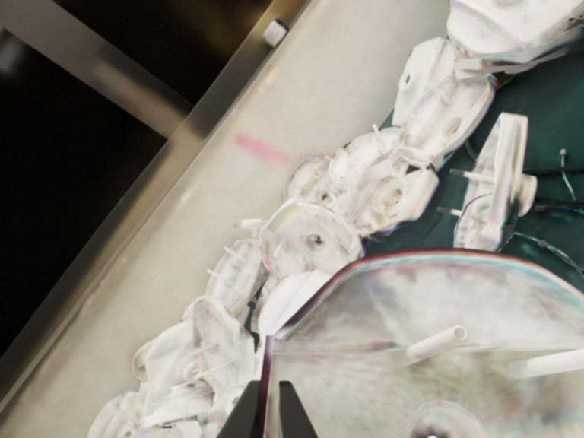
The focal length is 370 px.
Prompt: If you measured straight from the white housing located at (497, 195) to the spot at (40, 45) with a ruler, what would you get?
Response: My estimate is 23.8 inches.

Prompt: What depth does the camera see the white housing located at (497, 195) at?
Response: The camera is 9.3 inches from the white housing located at (497, 195).

Prompt: The spot at (402, 298) is how far from the camera?
Response: 4.5 inches or so.

Prompt: Which is farther out, the spot at (61, 232) or the spot at (40, 45)?
Response: The spot at (61, 232), it's more distant.

Prompt: How far back from the lens is the small whitish box located at (272, 42)?
Response: Roughly 21.6 inches from the viewpoint.

